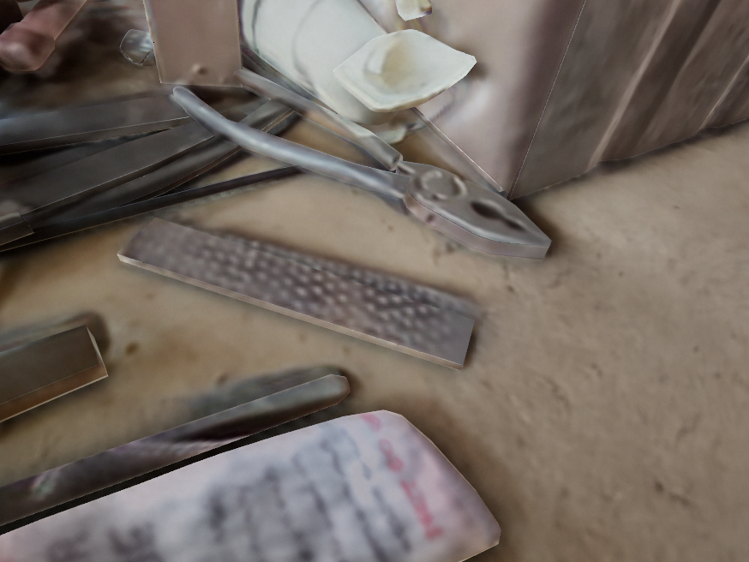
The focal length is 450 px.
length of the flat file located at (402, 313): 15.3 cm
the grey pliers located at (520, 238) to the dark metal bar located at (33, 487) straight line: 21.3 cm
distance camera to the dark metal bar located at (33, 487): 12.6 cm
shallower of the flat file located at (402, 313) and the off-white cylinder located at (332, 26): The flat file
